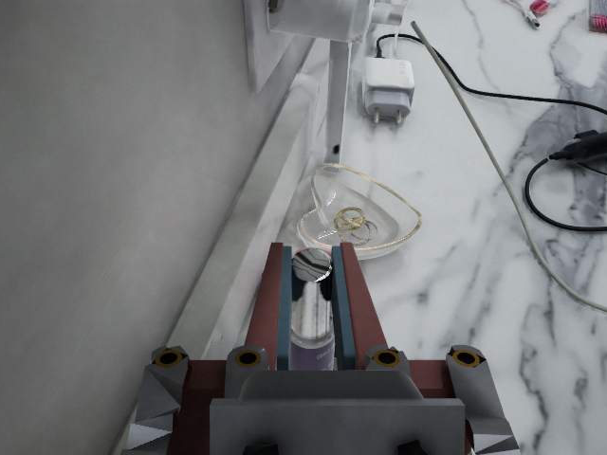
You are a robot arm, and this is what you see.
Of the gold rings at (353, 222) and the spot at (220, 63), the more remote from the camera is the gold rings at (353, 222).
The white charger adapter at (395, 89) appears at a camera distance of 0.478 metres.
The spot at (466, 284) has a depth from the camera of 0.361 metres.
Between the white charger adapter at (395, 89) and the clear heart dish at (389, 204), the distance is 0.140 metres.
